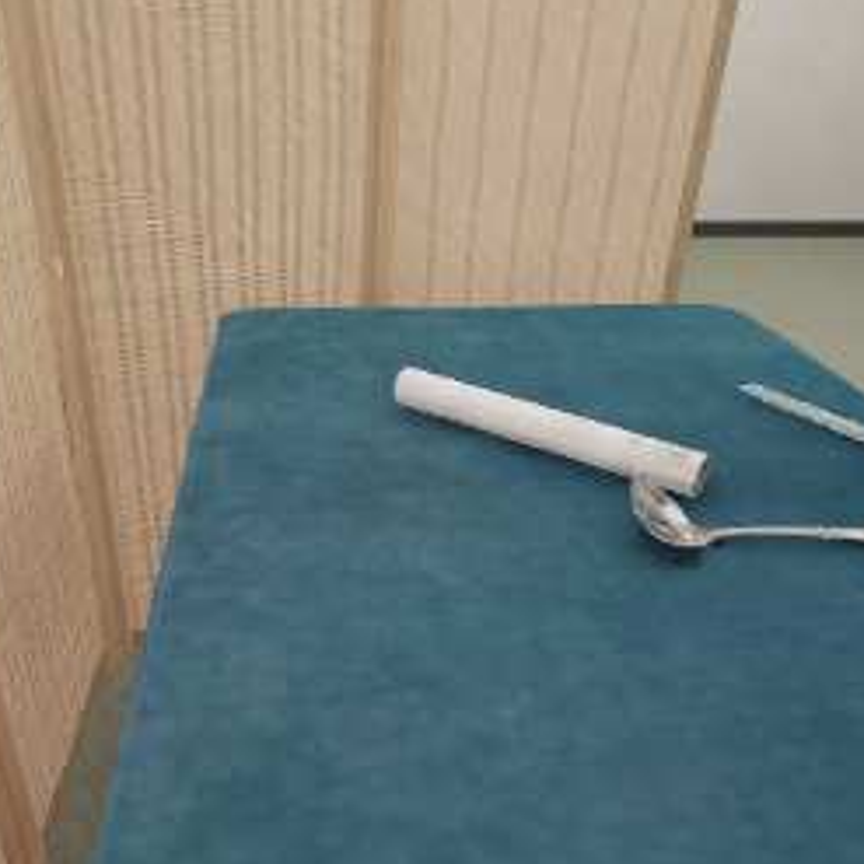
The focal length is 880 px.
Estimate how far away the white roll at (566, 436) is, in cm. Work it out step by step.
Real size ≈ 30.3 cm
Edges: (395, 386), (706, 477)
Size in pixels = √((706 − 395)² + (477 − 386)²) = 324 px
Distance from the camera = focal length × real size / size in pixels = 880 × 30.3 / 324 = 82.3 cm
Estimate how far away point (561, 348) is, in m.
1.060
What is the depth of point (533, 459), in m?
0.801
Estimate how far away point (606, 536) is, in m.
0.686
